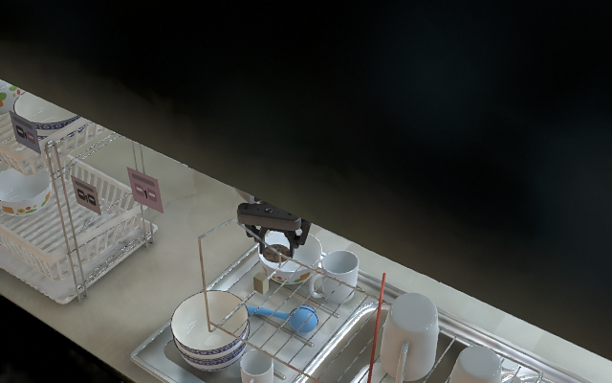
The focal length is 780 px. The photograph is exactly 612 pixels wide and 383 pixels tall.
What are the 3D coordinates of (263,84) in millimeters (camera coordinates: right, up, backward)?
(-50, 125, -913)

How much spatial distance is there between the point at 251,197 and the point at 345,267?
365 mm

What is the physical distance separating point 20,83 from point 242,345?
0.646 meters

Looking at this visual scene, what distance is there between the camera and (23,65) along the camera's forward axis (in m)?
1.199

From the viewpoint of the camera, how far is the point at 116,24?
101.5 cm

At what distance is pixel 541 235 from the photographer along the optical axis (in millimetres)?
789

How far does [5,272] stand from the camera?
178.6cm

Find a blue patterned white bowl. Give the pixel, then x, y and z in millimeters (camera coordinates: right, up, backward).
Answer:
(237, 354), at (-134, -321, -1533)

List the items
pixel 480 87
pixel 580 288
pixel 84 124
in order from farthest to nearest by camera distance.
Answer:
pixel 84 124, pixel 580 288, pixel 480 87

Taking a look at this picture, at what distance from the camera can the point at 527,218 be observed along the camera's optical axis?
31.07 inches

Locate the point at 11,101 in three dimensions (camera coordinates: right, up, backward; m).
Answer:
(-0.627, 0.191, -1.662)

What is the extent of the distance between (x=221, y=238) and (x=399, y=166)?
1083 millimetres

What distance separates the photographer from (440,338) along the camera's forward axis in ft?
5.424

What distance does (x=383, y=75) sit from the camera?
802 mm

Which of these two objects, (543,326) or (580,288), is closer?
(580,288)

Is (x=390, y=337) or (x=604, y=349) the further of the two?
(x=390, y=337)

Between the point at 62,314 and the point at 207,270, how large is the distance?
329 millimetres

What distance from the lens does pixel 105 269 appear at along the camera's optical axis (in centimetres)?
175.8
